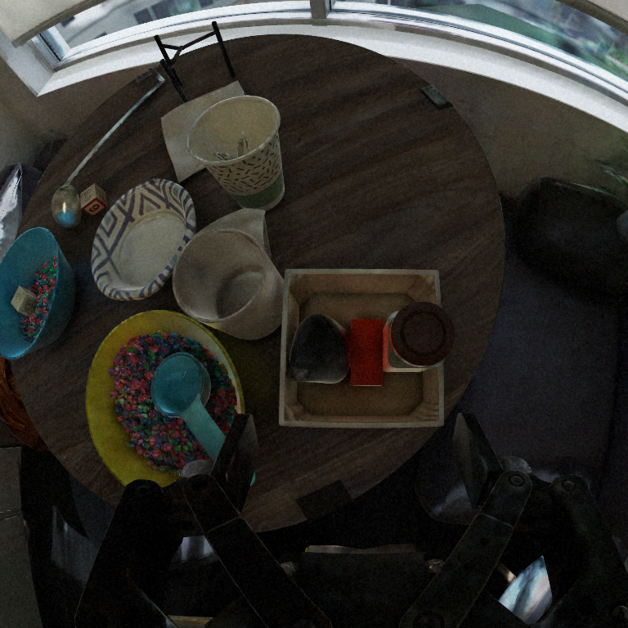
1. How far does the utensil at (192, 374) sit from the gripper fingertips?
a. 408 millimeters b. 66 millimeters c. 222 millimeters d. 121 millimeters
c
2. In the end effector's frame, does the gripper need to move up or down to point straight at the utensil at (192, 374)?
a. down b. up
a
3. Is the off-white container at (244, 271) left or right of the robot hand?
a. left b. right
a
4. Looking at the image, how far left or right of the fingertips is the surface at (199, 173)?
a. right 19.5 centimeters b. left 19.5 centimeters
b
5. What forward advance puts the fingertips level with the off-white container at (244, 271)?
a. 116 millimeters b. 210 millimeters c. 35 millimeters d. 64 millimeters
b
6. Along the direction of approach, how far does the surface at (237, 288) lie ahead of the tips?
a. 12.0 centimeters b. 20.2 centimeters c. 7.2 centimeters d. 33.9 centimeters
b
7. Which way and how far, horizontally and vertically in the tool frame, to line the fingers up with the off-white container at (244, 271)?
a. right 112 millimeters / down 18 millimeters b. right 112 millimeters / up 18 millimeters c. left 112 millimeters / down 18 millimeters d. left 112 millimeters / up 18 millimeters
d
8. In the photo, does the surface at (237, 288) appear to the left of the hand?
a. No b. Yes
b
